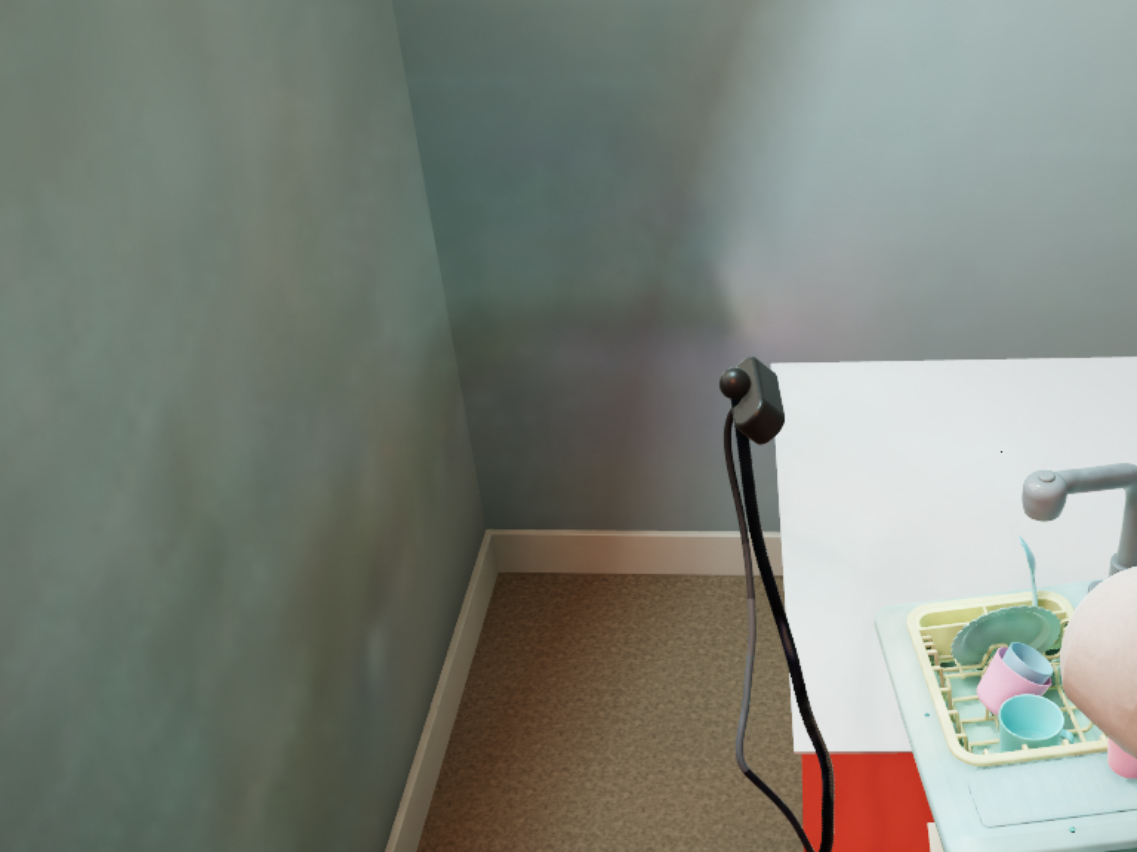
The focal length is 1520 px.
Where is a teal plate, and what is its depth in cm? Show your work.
Position in the image: (974, 647)
Endpoints: (953, 642), (1061, 624)
Size in the image = √((1061 − 953)² + (642 − 624)²) = 109 px
Actual size ≈ 8.9 cm
Distance = focal length × actual size ÷ size in the image = 1520 × 8.9 ÷ 109 = 124.1 cm
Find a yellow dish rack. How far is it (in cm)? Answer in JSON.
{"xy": [934, 639], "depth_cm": 126.3}
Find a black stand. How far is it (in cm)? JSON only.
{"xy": [757, 403], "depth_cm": 100.2}
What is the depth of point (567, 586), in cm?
264.4
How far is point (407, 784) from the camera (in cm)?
217.5
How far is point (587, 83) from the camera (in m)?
2.149
